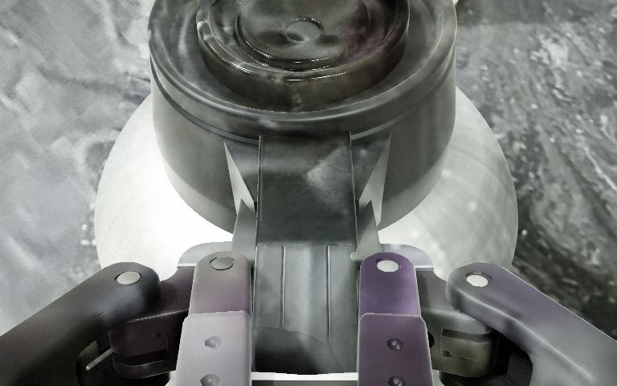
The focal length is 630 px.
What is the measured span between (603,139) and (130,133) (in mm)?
292

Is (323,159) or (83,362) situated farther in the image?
(323,159)

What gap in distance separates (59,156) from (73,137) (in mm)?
17

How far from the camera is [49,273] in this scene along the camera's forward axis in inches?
13.14

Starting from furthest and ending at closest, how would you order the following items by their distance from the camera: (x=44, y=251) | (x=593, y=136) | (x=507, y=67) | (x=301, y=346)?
1. (x=507, y=67)
2. (x=593, y=136)
3. (x=44, y=251)
4. (x=301, y=346)

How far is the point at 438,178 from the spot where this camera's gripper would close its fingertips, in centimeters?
5.1

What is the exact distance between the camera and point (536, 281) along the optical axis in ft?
1.068

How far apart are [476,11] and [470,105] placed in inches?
10.00

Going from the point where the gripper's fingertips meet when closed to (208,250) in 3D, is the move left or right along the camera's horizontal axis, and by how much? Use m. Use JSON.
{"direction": "left", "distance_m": 0.023}

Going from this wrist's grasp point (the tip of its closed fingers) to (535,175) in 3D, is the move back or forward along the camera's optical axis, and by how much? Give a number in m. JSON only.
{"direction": "forward", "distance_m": 0.190}

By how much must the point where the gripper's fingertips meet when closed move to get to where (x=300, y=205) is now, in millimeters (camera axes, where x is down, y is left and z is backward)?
(-4, 1, 30)

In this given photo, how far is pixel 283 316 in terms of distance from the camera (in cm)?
13.4

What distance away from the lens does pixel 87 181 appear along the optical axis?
0.371 metres

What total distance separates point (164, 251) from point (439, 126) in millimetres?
93

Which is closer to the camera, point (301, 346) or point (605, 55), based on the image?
point (301, 346)

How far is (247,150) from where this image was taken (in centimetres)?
16.2

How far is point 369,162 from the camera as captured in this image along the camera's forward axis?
0.159m

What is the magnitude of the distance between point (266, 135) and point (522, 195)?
0.794ft

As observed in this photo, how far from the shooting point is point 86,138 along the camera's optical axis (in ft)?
1.286

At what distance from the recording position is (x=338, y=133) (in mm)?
159

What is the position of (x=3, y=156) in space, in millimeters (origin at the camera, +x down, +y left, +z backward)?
(-22, 187, -384)

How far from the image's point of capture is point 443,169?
0.207 m

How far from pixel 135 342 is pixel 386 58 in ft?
0.318

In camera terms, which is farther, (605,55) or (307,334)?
(605,55)

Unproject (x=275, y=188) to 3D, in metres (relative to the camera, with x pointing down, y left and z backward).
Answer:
(-0.001, 0.008, -0.150)

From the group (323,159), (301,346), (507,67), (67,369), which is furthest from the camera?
(507,67)

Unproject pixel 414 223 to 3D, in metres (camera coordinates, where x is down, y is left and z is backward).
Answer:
(0.010, -0.033, -0.195)
